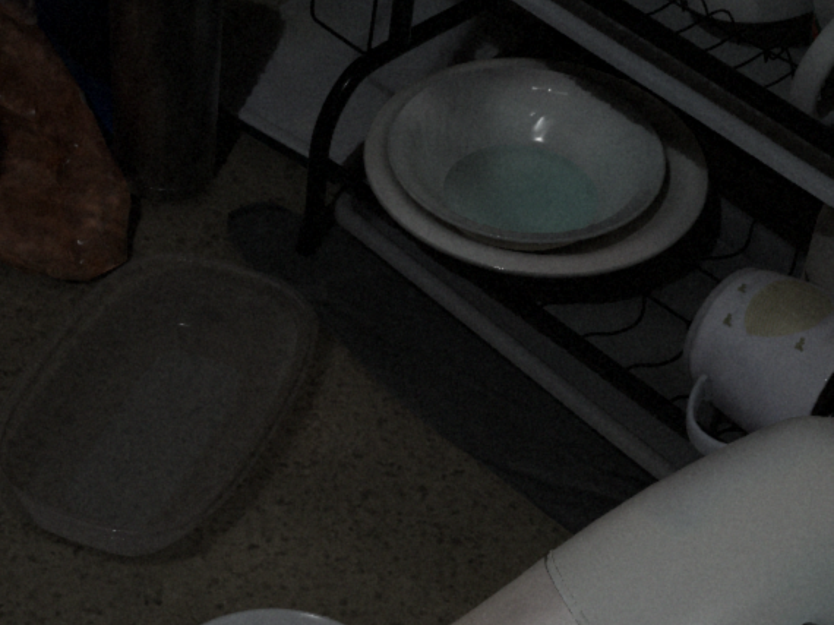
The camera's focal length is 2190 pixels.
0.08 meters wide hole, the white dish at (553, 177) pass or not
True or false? False
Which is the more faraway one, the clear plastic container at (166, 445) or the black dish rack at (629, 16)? The clear plastic container
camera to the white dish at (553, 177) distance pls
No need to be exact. 1.5 meters
